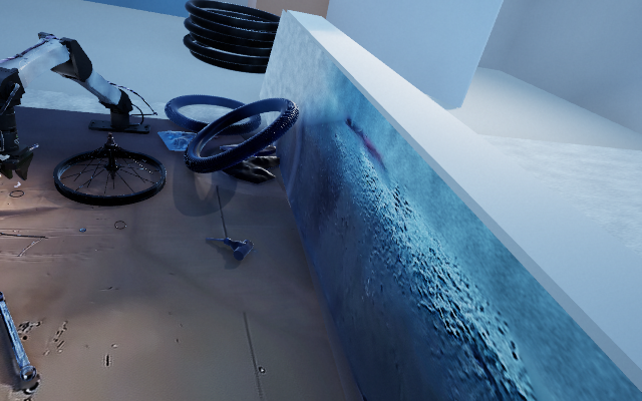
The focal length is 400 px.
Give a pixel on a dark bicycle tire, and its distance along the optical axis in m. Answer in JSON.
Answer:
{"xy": [200, 166], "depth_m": 1.236}

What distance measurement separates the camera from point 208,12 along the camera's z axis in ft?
7.575

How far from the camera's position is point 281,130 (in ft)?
4.064

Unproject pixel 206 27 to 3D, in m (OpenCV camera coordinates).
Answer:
(-0.674, -1.016, 2.343)

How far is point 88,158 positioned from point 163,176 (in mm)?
256

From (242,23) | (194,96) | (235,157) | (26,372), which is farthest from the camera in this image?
(242,23)

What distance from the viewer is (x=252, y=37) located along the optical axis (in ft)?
7.697

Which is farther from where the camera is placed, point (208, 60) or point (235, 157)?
point (208, 60)

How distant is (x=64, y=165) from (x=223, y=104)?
841 mm

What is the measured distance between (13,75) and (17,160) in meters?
0.199

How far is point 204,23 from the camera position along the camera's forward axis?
2.339 metres

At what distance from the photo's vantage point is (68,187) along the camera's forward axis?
106.9 cm

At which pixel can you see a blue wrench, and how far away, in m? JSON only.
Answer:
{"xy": [21, 355], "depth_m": 0.675}

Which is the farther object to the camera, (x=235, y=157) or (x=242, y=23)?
(x=242, y=23)

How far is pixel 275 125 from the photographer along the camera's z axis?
1233 millimetres

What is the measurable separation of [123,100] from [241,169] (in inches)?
18.81

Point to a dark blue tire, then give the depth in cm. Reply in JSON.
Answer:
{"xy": [197, 125], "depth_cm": 156.3}

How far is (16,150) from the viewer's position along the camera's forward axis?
3.250 ft

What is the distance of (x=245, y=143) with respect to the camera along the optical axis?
1.197m

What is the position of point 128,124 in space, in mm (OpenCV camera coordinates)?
(-709, -280, 1474)
